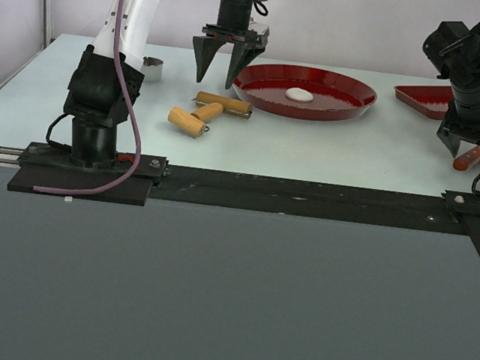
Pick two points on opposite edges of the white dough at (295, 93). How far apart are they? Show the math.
True span: about 5.8 cm
Opposite edges: (285, 91), (312, 98)
Span in pixels = sqrt((312 - 285)^2 + (98 - 91)^2) = 28 px
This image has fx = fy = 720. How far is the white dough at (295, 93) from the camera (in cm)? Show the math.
Depth = focal length * true span / span in pixels = 720 * 5.8 / 28 = 149.1 cm
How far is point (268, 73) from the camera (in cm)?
156.9
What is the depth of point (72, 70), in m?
1.47
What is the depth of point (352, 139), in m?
1.28
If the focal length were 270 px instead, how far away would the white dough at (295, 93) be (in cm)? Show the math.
Depth = focal length * true span / span in pixels = 270 * 5.8 / 28 = 55.9 cm
